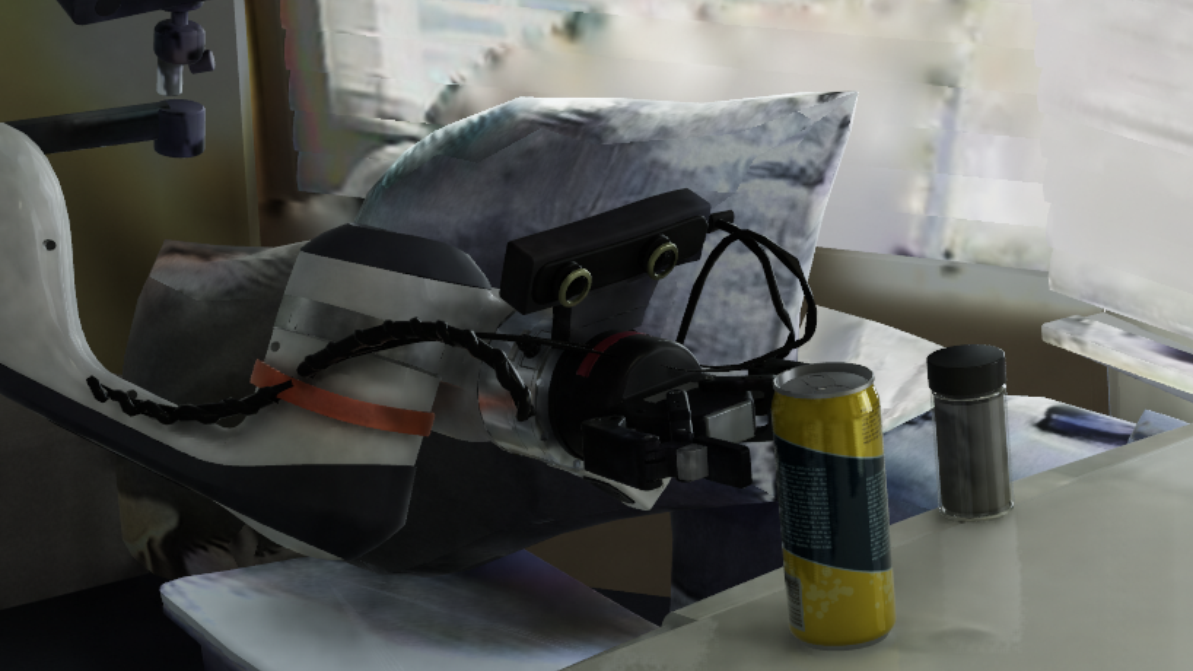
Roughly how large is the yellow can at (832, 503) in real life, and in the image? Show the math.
True size ≈ 15.1 cm
Edge pixels: (822, 362), (844, 650)
Apparent size = sqrt((844 - 822)^2 + (650 - 362)^2) = 289 px
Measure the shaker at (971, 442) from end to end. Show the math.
True size ≈ 7.3 cm
Edge pixels: (968, 395), (977, 520)
Apparent size = sqrt((977 - 968)^2 + (520 - 395)^2) = 125 px
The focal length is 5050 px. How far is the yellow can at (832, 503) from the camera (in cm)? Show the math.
Distance from the camera = focal length * true size / apparent size = 5050 * 15.1 / 289 = 263.9 cm
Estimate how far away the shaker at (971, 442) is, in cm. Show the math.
Distance from the camera = focal length * true size / apparent size = 5050 * 7.3 / 125 = 294.9 cm
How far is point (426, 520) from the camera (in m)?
4.493
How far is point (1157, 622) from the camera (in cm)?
265.5
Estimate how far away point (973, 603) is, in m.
2.704
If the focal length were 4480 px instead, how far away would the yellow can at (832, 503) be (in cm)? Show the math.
Distance from the camera = focal length * true size / apparent size = 4480 * 15.1 / 289 = 234.1 cm
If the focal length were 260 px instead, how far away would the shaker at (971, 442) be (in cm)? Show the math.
Distance from the camera = focal length * true size / apparent size = 260 * 7.3 / 125 = 15.2 cm
